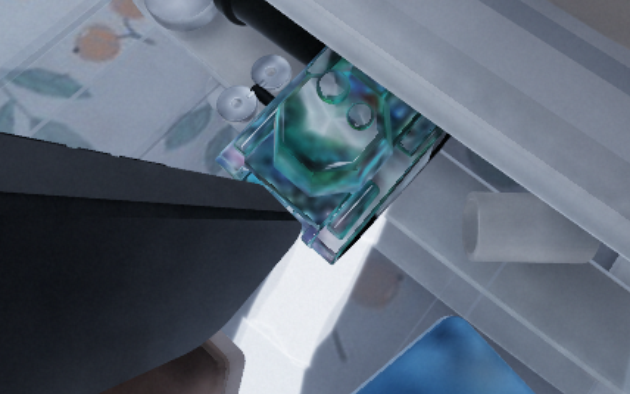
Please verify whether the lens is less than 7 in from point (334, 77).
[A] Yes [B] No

[A] Yes

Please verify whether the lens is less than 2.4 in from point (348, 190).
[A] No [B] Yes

[A] No

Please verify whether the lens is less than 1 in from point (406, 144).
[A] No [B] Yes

[A] No

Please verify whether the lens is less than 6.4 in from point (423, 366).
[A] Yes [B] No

[A] Yes

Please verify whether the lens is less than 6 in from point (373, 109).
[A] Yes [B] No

[A] Yes

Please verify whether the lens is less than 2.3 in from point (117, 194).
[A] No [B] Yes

[B] Yes

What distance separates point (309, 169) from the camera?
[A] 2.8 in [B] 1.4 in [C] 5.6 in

[A] 2.8 in

